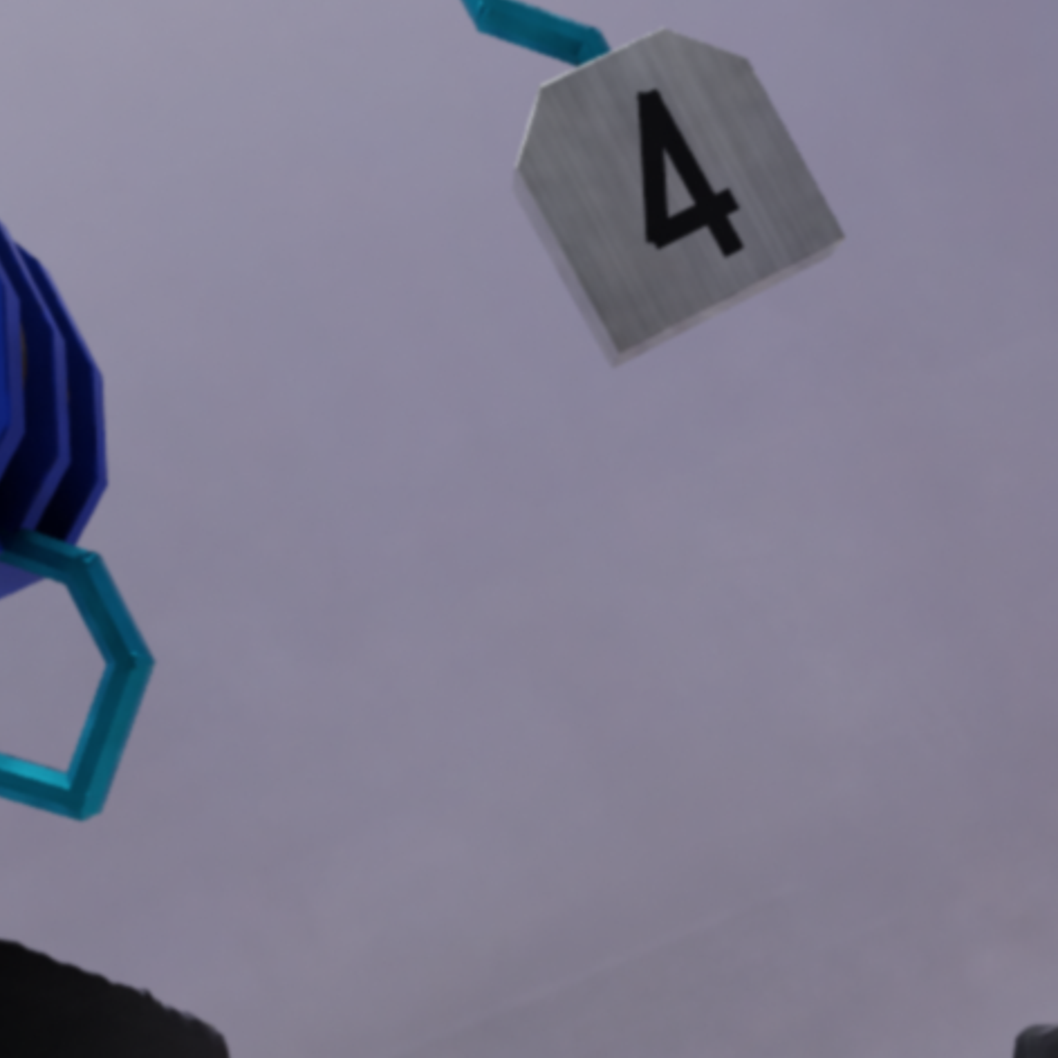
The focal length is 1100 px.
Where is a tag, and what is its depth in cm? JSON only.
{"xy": [617, 209], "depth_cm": 13.6}
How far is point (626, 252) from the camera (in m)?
0.136
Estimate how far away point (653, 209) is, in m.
0.136
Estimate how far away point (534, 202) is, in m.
0.134
